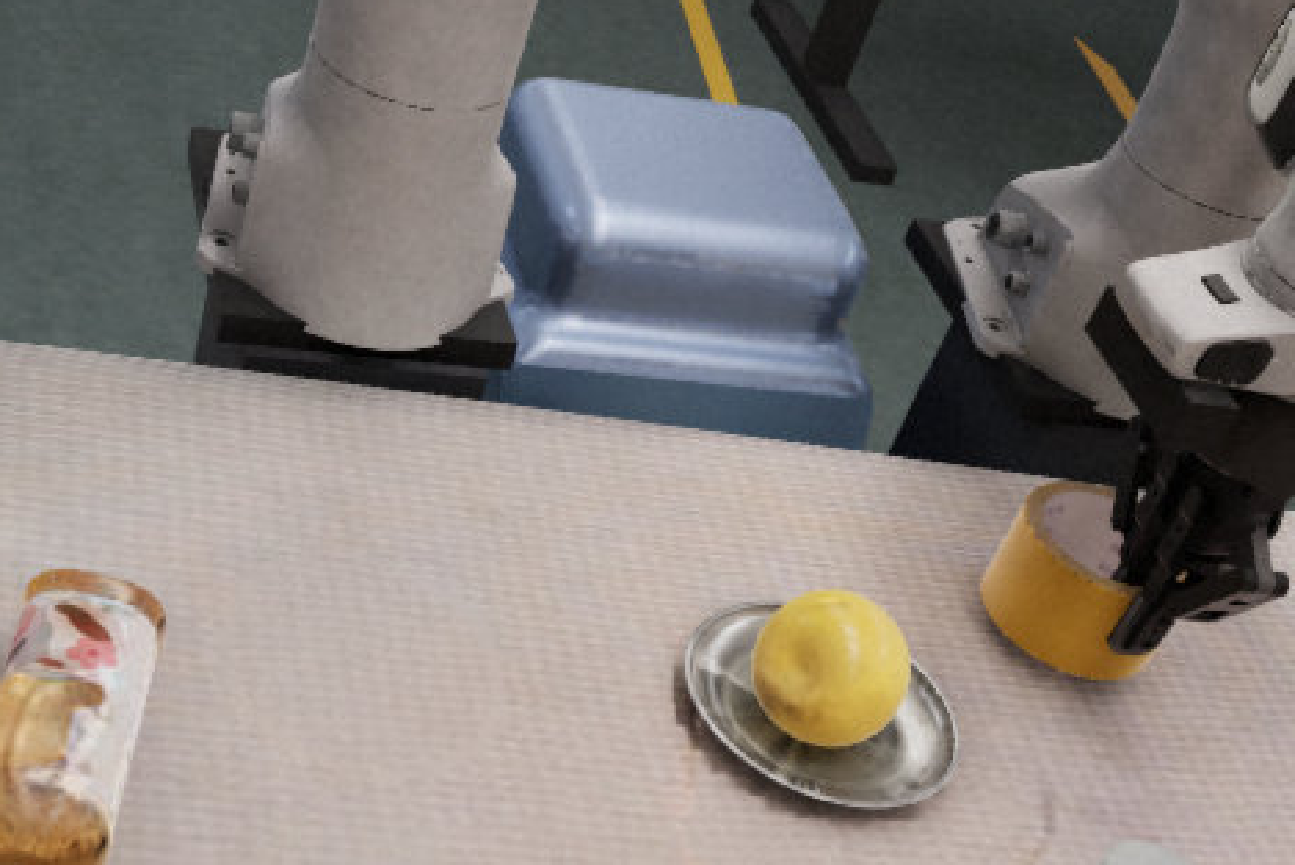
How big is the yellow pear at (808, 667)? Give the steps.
Actual size ~ 7.2 cm
Edges: (751, 667), (911, 667)
Apparent size = 911 - 751 = 160 px
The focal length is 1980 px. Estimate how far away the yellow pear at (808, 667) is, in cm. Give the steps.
Distance = focal length * actual size / apparent size = 1980 * 7.2 / 160 = 89.1 cm
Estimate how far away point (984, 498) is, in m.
1.144
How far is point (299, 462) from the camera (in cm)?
101.9
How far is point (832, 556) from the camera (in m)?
1.066
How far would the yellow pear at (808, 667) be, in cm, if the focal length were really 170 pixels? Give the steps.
Distance = focal length * actual size / apparent size = 170 * 7.2 / 160 = 7.7 cm
